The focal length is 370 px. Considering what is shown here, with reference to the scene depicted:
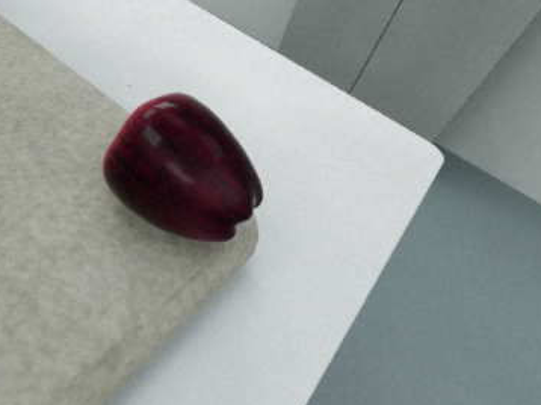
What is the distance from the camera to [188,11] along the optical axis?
56.3 centimetres

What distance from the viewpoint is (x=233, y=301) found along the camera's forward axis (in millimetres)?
244

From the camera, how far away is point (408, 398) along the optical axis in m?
1.082

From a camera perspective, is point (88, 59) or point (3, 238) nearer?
point (3, 238)

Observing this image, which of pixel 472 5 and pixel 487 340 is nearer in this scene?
pixel 487 340

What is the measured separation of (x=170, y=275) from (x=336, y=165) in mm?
257

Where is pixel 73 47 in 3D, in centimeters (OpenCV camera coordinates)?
(-22.2, -17.2, 38.4)

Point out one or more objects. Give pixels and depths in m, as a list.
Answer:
- red apple [162,171]: 0.158 m

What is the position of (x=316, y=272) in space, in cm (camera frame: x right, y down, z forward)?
(3.0, 5.3, 28.8)

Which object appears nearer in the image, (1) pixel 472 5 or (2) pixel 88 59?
(2) pixel 88 59

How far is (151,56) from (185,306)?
345 mm

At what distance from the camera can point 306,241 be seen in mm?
307

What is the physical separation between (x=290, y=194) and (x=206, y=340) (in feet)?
0.528

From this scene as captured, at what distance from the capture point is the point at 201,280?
0.198 m

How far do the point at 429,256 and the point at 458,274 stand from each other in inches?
4.55

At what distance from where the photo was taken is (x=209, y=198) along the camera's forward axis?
0.166 m

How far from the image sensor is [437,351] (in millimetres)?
1231

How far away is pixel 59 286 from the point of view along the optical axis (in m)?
0.155
